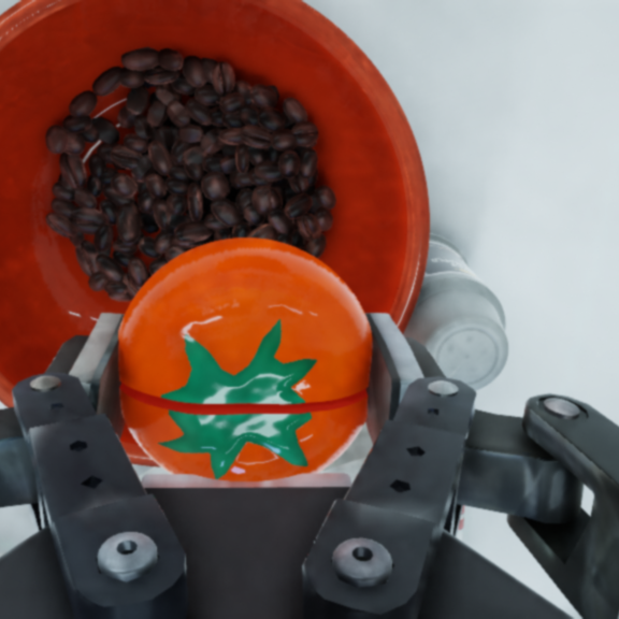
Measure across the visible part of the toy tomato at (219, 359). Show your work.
True size ≈ 5.3 cm
Opposite edges: (118, 359), (371, 359)
Apparent size = 371 − 118 = 253 px
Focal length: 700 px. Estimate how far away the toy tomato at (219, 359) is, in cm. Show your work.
Depth = focal length × true size / apparent size = 700 × 5.3 / 253 = 14.7 cm
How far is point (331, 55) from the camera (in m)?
0.205
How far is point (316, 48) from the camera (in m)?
0.208
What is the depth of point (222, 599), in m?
0.081
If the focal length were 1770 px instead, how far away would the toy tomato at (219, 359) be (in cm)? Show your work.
Depth = focal length × true size / apparent size = 1770 × 5.3 / 253 = 37.1 cm
